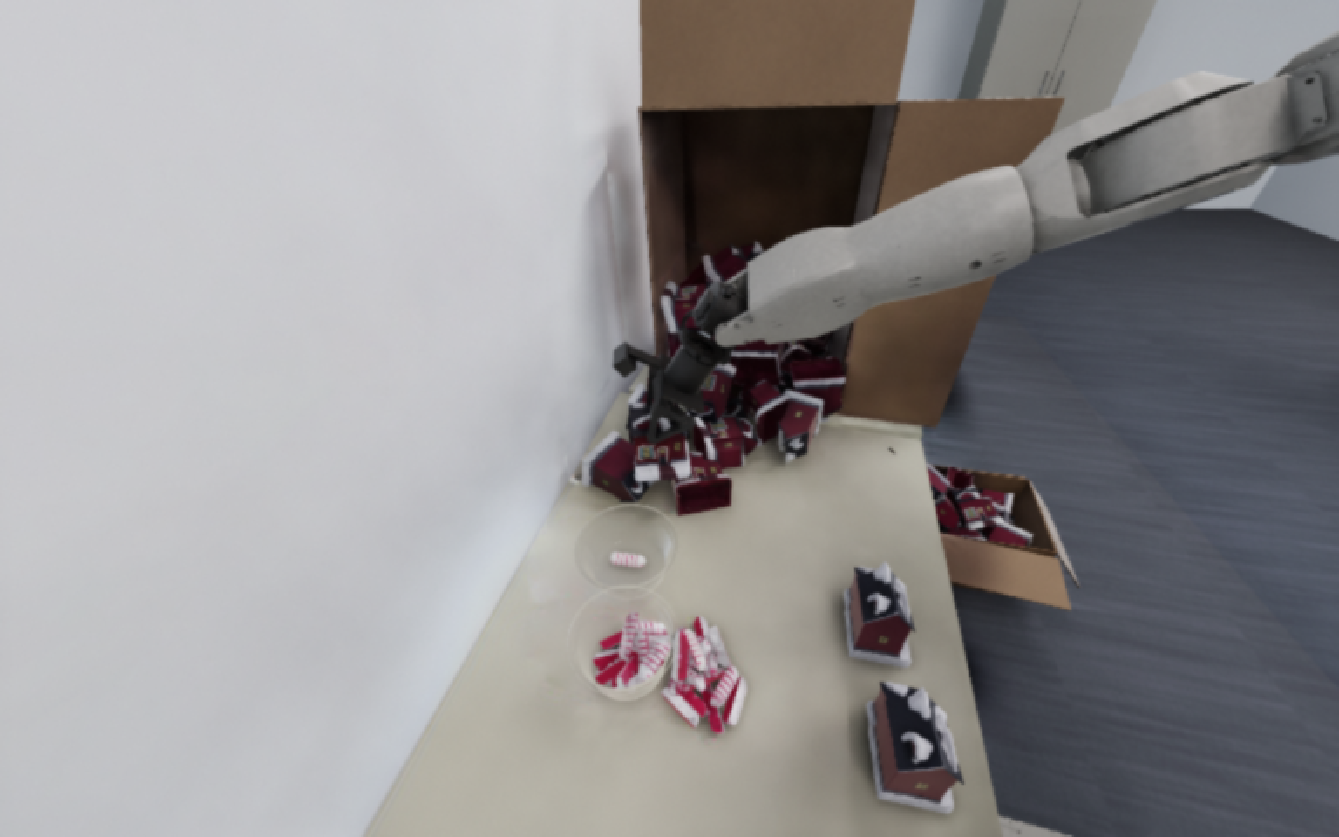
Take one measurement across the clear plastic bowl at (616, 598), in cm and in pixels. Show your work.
Actual span ≈ 12.7 cm
Edge pixels: (596, 692), (648, 589)
Apparent span = sqrt((648 - 596)^2 + (692 - 589)^2) = 115 px
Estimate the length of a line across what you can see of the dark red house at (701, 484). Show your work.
Actual span ≈ 9.7 cm
Edge pixels: (694, 453), (707, 510)
Apparent span = sqrt((707 - 694)^2 + (510 - 453)^2) = 58 px
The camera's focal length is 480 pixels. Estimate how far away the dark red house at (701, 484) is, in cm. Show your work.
Depth = focal length * actual span / apparent span = 480 * 9.7 / 58 = 80.3 cm
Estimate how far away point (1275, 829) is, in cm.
98.4
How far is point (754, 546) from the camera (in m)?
0.73
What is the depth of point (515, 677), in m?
0.59
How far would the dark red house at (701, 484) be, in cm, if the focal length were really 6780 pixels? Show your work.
Depth = focal length * actual span / apparent span = 6780 * 9.7 / 58 = 1133.9 cm
